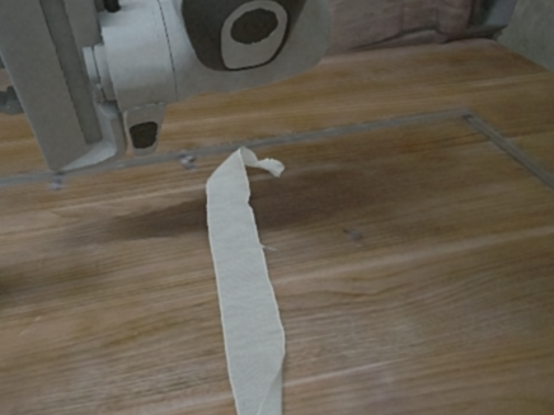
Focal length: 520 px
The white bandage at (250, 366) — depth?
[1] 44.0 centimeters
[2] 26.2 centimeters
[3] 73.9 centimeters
[1] 44.0 centimeters
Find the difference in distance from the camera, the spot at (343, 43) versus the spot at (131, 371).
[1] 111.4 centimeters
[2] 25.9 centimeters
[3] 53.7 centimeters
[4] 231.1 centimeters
[3] 53.7 centimeters
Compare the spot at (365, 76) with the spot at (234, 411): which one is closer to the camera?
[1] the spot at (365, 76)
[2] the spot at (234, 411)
[2] the spot at (234, 411)
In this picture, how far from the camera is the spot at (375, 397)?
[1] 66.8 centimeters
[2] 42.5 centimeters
[2] 42.5 centimeters
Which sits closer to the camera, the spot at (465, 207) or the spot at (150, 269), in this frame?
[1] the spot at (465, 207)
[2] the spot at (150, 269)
[2] the spot at (150, 269)
